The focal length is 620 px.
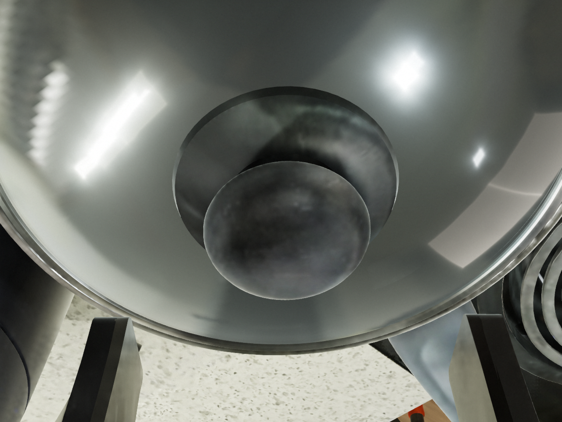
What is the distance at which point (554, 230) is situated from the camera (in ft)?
1.062

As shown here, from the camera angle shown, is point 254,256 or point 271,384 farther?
point 271,384

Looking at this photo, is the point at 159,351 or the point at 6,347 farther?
the point at 159,351

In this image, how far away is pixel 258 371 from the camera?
495 millimetres

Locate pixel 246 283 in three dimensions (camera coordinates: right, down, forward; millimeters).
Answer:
(-9, 18, 156)

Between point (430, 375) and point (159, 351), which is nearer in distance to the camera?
point (430, 375)

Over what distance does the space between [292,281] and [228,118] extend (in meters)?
0.043

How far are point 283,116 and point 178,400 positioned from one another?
41.7 centimetres

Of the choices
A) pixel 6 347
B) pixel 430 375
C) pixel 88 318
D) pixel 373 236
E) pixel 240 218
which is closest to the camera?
pixel 240 218

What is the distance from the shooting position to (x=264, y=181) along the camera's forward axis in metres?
0.141

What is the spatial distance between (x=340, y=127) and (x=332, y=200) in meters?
0.022

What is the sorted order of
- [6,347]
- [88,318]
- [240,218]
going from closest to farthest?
[240,218] < [6,347] < [88,318]

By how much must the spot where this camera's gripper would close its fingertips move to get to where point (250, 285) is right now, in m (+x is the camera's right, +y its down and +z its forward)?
(-0.011, -0.005, 0.019)

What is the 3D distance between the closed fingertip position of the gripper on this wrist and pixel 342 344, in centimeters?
11.0

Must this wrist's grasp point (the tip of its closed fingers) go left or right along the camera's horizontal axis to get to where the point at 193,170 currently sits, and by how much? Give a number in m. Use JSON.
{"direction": "left", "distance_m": 0.026}

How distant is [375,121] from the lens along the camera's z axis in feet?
0.516

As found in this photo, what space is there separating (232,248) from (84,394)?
5.1 cm

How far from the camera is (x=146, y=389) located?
19.99 inches

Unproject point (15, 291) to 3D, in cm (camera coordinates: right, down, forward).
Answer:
(-10.2, 3.1, 24.0)

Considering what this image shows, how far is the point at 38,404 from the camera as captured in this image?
1.702 ft

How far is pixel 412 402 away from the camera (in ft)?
1.714

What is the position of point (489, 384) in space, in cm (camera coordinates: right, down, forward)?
(3.7, 3.1, 11.2)

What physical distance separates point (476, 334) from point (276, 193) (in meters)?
0.052

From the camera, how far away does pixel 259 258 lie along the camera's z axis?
0.488 feet

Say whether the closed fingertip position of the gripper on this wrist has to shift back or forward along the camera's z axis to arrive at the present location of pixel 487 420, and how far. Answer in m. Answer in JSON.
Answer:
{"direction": "back", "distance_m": 0.026}

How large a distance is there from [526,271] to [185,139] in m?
0.250

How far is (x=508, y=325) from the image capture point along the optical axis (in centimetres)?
37.9
